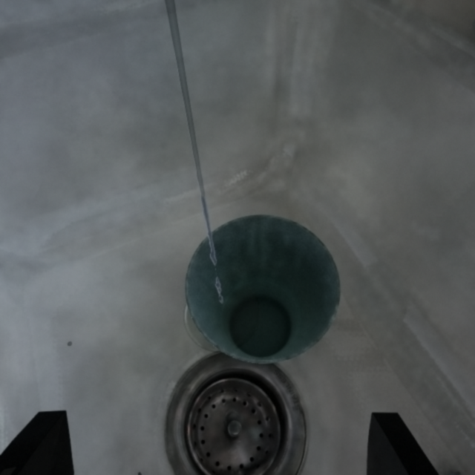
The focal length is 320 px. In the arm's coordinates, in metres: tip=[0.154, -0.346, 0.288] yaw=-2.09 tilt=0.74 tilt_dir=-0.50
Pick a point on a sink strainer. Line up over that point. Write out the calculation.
Sink strainer: pixel (246, 433)
Where the gripper would land: (235, 430)
Gap right in the picture: about 0.010 m
Gap up in the picture: about -0.003 m
Picture right, in the arm's axes = (cos(yaw), sin(yaw)) = (cos(-2.09), sin(-2.09)) = (-0.496, -0.868)
Picture up, in the arm's axes = (-sin(yaw), cos(yaw)) = (0.868, -0.496)
Move = gap right * picture right + gap up * picture up = 0.010 * (-0.496, -0.868) + (-0.003) * (0.868, -0.496) = (-0.008, -0.007) m
Goal = tip + move = (0.154, -0.346) + (-0.008, -0.007) = (0.146, -0.353) m
Distance to move = sqrt((-0.008)^2 + (-0.007)^2) = 0.011 m
Lined up before the move (within 0.02 m)? 0.011 < 0.02, so yes
